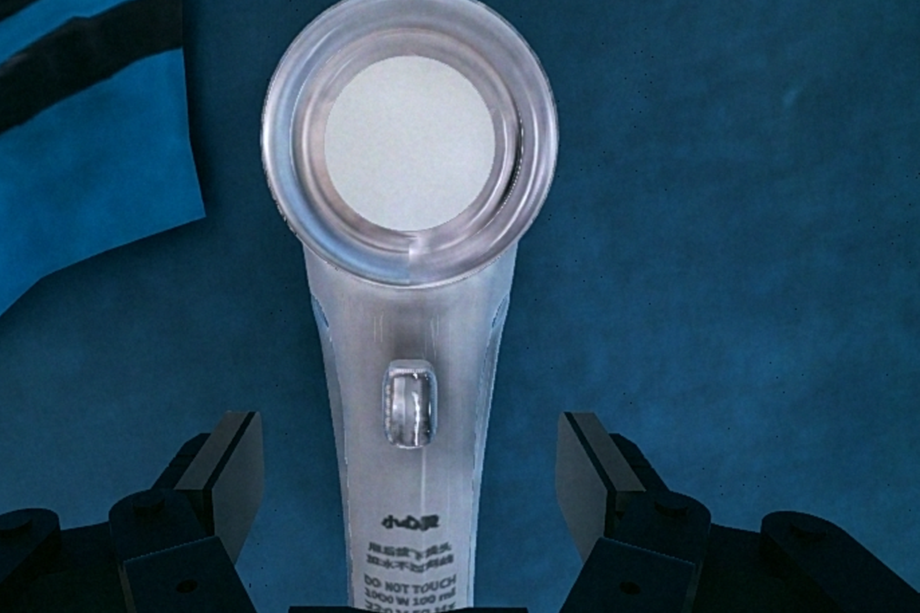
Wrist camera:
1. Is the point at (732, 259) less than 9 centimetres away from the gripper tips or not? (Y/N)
N
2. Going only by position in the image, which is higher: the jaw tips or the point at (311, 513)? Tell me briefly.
The jaw tips are higher in the image.
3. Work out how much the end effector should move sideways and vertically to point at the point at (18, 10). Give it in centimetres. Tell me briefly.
Shift it 12.1 centimetres to the left and 10.7 centimetres up.
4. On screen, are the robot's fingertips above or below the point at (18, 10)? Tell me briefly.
In the photo, the robot's fingertips are below the point at (18, 10).
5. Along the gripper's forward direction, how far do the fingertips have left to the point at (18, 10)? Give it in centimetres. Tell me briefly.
The point at (18, 10) is 8.1 centimetres ahead.
